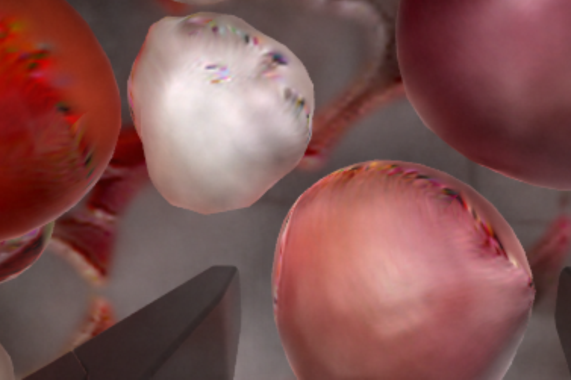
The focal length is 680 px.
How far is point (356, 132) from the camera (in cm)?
11.9
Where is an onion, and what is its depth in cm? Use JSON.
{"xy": [377, 246], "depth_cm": 9.1}
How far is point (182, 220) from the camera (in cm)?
12.5
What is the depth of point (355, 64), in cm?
11.3
